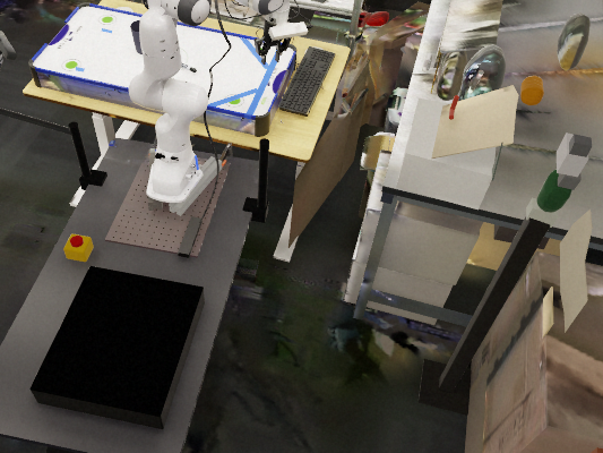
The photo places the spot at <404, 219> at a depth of 2.39 m.
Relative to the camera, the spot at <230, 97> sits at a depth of 2.52 m.
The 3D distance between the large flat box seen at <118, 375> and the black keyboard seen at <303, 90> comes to 1.46 m.
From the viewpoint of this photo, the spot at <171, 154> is 2.11 m away.
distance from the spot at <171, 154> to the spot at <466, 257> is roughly 1.18 m
